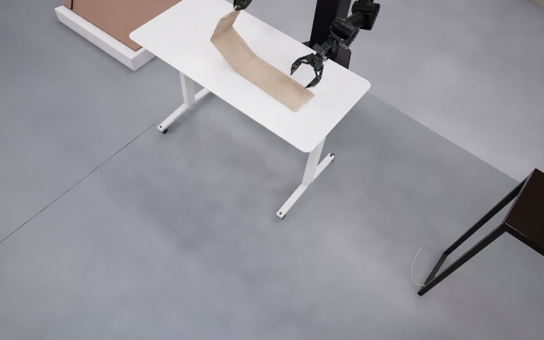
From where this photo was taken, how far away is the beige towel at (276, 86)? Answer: 2.08 metres.
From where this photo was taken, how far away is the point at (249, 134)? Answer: 2.89 metres.
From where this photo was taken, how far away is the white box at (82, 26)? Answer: 3.20 metres.
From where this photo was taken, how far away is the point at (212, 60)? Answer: 2.16 metres.
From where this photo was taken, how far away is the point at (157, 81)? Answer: 3.11 metres.
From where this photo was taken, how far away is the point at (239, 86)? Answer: 2.07 metres.
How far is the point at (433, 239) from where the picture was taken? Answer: 2.55 metres.
